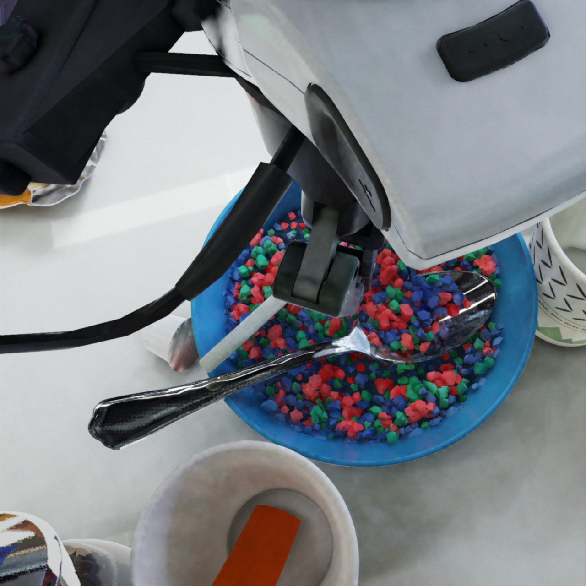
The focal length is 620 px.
Input: camera to the spot at pixel <388, 333> longer than camera to the spot at pixel <152, 317>?
Options: Yes | No
Output: Yes
Input: Depth ordering question: the serving spoon at <106, 423> in front of the spot at pixel <10, 515> relative to the camera?
Options: Yes | No
Output: No
Input: What distance is the spot at pixel <356, 437> from the camera at?
Options: 48.5 cm | 20.3 cm | 31.4 cm
Output: 31.4 cm
Input: How far away from the viewer does the spot at pixel <524, 97> sit?
Options: 11.6 cm | 23.8 cm
Output: 11.6 cm
Input: What depth would a depth sensor at the camera report for the spot at pixel <415, 326>?
Options: 20.2 cm | 32.4 cm | 52.2 cm
Output: 32.4 cm
Input: Depth estimate for the spot at pixel <560, 565>, please.
Options: 32.0 cm | 44.9 cm
Output: 32.0 cm
